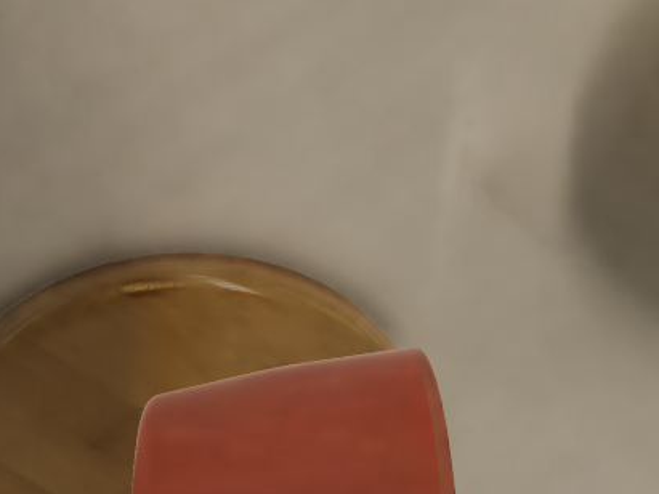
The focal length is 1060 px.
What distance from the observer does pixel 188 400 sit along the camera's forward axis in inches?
5.81

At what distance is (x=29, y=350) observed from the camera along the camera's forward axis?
1.021 feet

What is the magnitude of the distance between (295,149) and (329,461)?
0.182 meters

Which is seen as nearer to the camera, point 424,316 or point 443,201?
point 443,201

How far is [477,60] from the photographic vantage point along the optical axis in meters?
0.302

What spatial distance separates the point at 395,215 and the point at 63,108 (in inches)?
4.07

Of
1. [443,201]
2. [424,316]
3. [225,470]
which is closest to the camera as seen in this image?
[225,470]

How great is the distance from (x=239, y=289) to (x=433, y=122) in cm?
7.5

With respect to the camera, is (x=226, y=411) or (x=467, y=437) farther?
(x=467, y=437)

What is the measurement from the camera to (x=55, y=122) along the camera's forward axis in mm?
290

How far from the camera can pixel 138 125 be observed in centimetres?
29.5

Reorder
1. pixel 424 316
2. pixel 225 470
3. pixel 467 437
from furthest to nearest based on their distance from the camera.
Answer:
1. pixel 467 437
2. pixel 424 316
3. pixel 225 470

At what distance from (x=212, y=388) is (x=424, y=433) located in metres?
0.032

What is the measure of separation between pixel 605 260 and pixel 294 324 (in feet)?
0.340

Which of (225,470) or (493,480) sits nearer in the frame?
(225,470)

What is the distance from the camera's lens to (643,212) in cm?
33.9

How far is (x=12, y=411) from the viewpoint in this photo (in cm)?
32.2

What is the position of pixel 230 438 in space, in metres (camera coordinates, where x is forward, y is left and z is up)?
(0.138, 0.013, -0.025)

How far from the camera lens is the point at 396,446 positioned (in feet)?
0.442

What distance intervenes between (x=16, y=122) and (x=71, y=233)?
38mm

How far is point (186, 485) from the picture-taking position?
0.442 feet

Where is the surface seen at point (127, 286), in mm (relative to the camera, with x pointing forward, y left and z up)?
(307, 59, -11)

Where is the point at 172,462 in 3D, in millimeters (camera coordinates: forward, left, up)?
(137, 20, -28)
